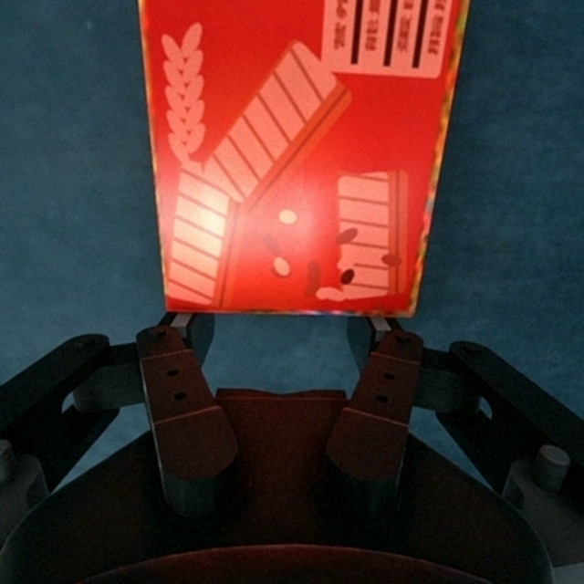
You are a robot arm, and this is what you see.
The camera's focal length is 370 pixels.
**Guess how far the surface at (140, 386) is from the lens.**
10.7 centimetres

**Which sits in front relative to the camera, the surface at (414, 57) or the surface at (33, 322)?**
the surface at (414, 57)

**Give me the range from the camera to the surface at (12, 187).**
16.0 centimetres

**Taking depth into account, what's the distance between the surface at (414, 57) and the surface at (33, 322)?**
19.7 centimetres

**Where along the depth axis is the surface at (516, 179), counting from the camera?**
16.2 centimetres

